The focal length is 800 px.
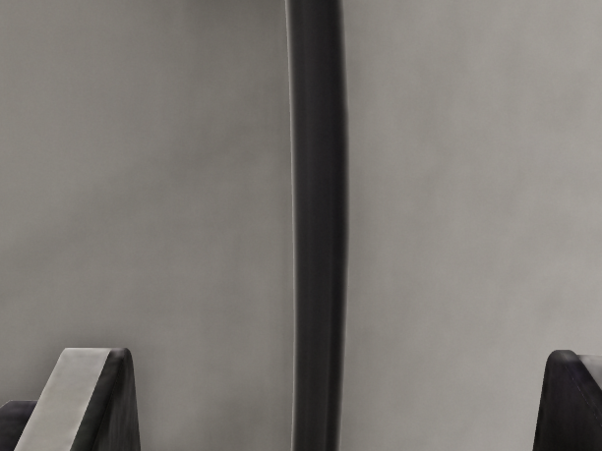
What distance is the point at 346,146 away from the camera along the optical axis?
0.287ft

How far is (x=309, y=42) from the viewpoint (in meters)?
0.085

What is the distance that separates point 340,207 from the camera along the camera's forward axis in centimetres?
8.5

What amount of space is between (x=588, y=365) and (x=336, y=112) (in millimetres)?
35

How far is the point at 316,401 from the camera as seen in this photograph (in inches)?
3.29

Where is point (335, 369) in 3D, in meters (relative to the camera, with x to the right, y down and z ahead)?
(0.004, 0.015, 0.085)

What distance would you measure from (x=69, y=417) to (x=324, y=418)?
0.091ft

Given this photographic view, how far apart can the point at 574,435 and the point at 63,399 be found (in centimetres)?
4.6

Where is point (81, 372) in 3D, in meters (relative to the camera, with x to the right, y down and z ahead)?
(-0.020, 0.014, 0.074)

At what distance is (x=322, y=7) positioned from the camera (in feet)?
0.277

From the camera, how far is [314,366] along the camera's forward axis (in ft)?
0.275

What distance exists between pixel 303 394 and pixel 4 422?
3.0 cm

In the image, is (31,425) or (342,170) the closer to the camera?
(31,425)

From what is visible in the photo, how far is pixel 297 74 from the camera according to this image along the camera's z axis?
8.5 cm

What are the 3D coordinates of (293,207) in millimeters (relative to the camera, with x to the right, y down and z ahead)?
(-1, -2, 87)

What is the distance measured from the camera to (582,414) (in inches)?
2.84

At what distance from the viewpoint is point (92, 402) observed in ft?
0.226

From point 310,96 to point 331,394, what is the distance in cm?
3.1
